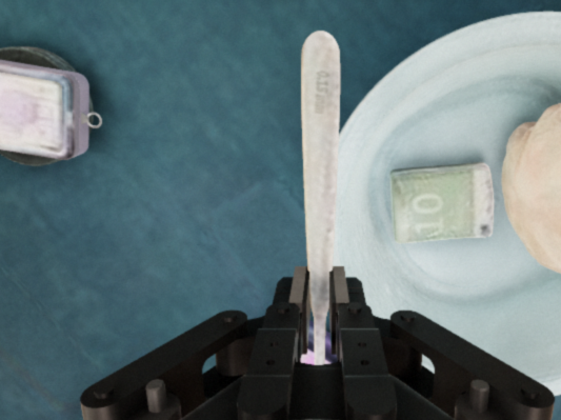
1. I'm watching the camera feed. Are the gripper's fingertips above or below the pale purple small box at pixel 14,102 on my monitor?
Below
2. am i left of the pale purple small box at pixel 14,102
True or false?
False
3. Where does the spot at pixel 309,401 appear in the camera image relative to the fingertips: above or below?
Below
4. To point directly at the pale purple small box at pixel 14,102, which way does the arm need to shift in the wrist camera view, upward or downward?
Up
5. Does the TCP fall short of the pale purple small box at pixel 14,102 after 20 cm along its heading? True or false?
False
